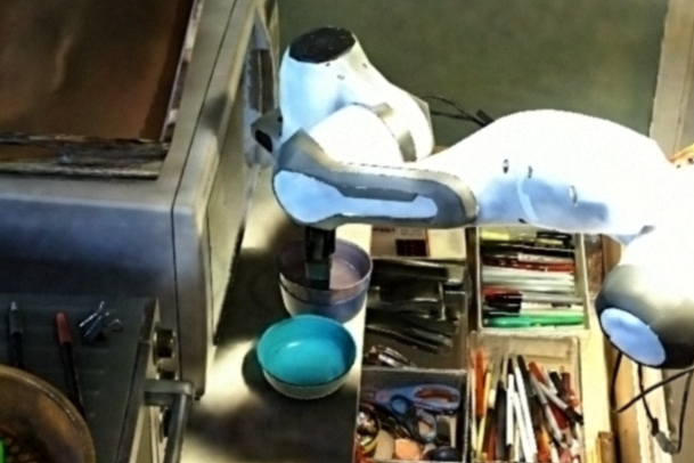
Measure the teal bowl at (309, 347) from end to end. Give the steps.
True size: about 11.5 cm
Opposite edges: (257, 356), (356, 356)
Size in the image = 356 - 257 = 99 px
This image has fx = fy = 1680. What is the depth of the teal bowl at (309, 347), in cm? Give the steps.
Distance = focal length * true size / size in the image = 1680 * 11.5 / 99 = 195.2 cm
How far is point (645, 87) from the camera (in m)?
2.42
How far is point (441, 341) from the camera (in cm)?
227.5
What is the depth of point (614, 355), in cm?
229.0
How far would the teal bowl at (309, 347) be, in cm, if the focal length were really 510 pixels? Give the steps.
Distance = focal length * true size / size in the image = 510 * 11.5 / 99 = 59.2 cm
